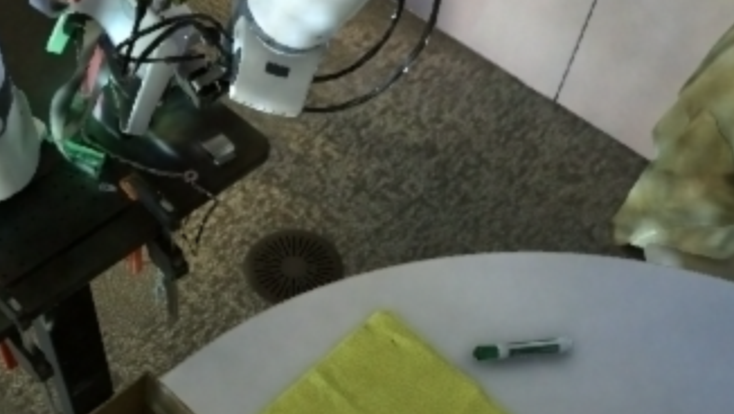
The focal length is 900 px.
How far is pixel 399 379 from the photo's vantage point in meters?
1.124

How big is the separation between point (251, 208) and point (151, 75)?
1.188 m

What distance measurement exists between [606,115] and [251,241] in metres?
0.951

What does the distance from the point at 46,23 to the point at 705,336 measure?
3.278 ft

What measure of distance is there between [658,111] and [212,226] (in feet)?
3.533

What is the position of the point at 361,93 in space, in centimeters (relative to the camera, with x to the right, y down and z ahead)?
(-2.6, -29.9, 249.7)

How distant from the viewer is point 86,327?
125.7 centimetres

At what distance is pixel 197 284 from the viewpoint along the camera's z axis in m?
2.043

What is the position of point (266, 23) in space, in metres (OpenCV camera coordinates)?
(-0.084, -0.149, 0.756)

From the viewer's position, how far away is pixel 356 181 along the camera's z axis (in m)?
2.297

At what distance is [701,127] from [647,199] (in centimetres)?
17.0

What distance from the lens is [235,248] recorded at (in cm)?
212.1

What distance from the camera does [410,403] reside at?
110.4 centimetres

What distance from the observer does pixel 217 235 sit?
2141 mm

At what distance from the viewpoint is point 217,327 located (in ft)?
6.484

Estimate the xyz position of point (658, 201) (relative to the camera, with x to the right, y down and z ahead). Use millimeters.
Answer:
(431, -3, 1512)

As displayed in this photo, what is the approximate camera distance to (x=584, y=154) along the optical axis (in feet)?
7.975

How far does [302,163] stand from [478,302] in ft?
3.826
